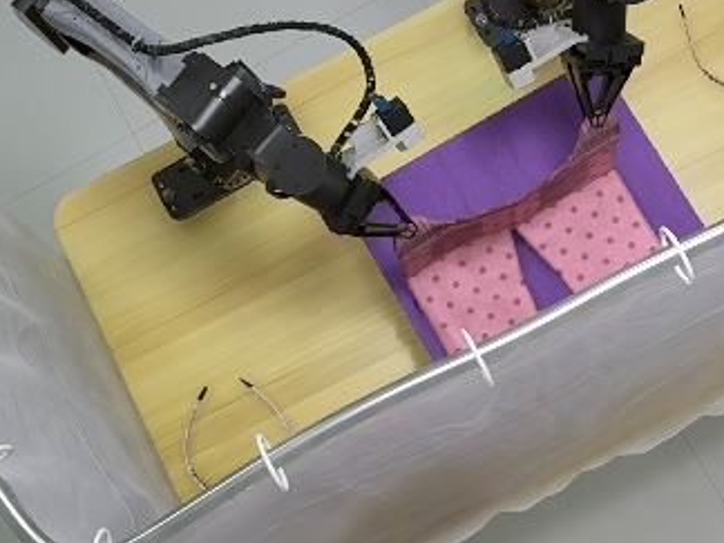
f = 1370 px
### How much distance separates the camera from the spot at pixel (383, 191), in meters? Answer in JSON.
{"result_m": 1.43}

### What's the camera depth reading for the spot at pixel (537, 407), in meters? Answer in JSON.
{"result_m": 1.35}

### Tell me the distance between the camera and the spot at pixel (577, 1). Report lengths in meters. Answer in JSON.
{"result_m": 1.40}

### closest to cam between the spot at pixel (599, 398) and the spot at pixel (539, 112)? Answer in JSON.
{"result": "spot at pixel (599, 398)"}

